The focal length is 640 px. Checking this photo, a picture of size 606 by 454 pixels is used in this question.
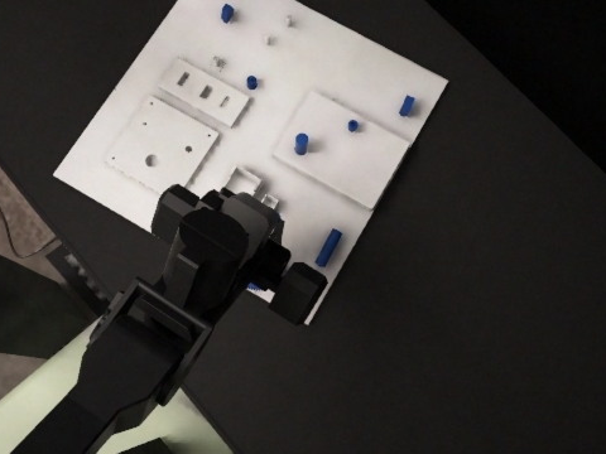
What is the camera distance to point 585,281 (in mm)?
825

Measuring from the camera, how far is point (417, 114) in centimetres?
86.8

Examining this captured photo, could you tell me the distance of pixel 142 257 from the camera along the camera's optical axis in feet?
2.670

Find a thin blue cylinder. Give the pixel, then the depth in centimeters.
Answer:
(322, 259), 80.0 centimeters

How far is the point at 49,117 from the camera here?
857 mm

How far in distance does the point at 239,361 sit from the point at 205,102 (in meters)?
0.341

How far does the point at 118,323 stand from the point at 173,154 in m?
0.375

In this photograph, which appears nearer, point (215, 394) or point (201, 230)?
point (201, 230)

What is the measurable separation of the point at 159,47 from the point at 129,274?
12.46 inches

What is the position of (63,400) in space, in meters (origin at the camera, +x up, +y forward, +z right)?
(-0.124, 0.455, -0.171)

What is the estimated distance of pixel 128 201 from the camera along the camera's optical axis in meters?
0.825

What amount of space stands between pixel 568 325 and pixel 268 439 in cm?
39.7

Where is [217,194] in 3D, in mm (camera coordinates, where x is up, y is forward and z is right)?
(29, 587, -78)

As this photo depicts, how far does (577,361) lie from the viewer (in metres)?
0.800

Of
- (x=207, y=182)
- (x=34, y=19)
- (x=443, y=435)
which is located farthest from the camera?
(x=34, y=19)

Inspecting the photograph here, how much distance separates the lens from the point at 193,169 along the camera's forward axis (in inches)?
32.69

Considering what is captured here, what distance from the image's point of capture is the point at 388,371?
2.589ft
